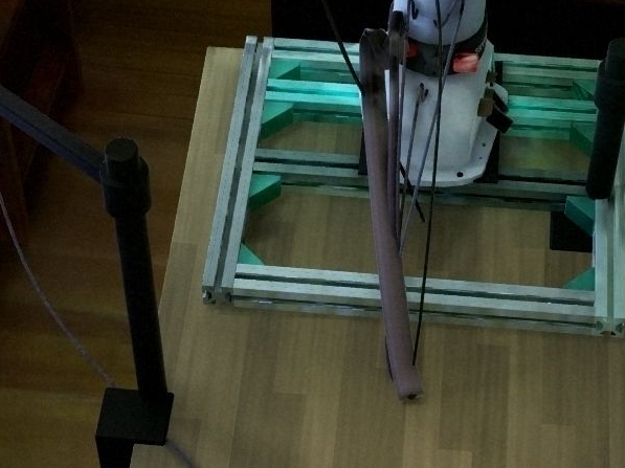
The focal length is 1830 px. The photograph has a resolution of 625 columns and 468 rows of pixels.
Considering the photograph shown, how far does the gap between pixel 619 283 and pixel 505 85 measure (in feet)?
1.179

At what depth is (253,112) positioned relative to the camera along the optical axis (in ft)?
7.540

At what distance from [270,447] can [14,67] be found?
1.594 metres

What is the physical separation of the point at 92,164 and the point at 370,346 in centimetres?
46.4

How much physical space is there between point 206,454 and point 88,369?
1091 mm

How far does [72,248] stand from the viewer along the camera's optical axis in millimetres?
3242

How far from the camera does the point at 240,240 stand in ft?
7.108

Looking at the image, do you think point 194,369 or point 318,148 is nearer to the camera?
point 194,369

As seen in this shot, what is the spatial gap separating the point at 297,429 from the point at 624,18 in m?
1.220

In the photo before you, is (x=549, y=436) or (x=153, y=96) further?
(x=153, y=96)

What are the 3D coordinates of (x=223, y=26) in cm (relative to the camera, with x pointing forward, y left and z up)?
(358.9, 17.5, 40.8)

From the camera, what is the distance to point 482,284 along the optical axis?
2.122 metres

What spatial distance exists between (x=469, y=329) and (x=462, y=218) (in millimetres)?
169

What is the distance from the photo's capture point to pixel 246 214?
2205mm

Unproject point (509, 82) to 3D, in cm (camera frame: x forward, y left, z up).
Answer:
(236.3, -25.5, 19.6)

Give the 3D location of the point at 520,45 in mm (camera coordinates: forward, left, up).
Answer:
(3063, -349, 316)

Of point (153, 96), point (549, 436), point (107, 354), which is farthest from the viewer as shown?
point (153, 96)

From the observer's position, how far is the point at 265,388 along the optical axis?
2075mm

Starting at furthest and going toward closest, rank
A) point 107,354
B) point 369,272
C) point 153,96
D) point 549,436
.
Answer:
point 153,96
point 107,354
point 369,272
point 549,436

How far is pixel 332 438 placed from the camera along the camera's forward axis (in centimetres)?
203.2

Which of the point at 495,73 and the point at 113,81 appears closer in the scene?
the point at 495,73

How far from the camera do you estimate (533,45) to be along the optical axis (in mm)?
3059

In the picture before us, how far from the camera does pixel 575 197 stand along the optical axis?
7.250 feet
